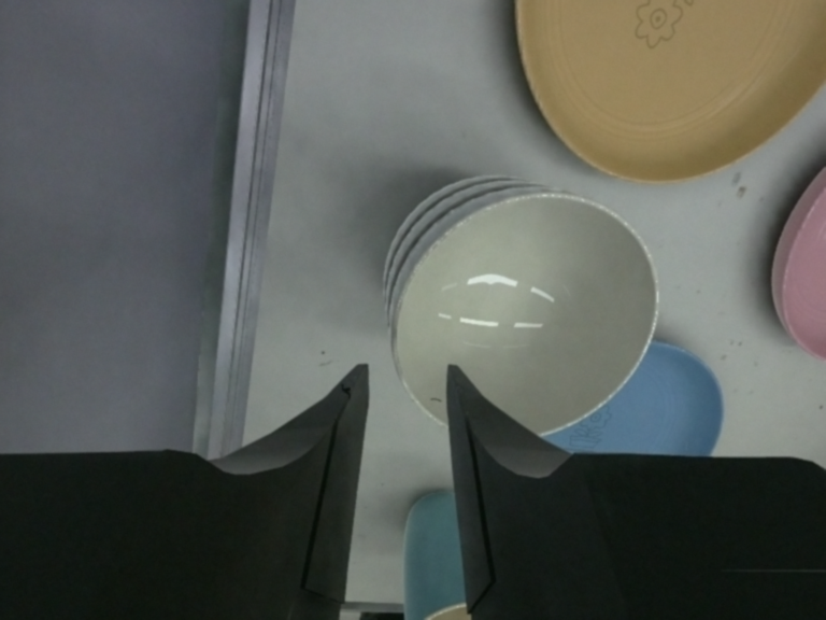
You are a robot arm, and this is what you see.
> Which way is the white bowl at (496,290), left or right of the gripper jaws? Tell me briefly.
Right, as far as I can tell.
> How far is it, along the gripper's heading, from the fingertips to the white bowl at (496,290)? Tell me briefly.
Something like 7.7 cm.
> how far sideways is the point at (26,144) from the tool tip
Tell me briefly.
About 11.2 cm left, I think.
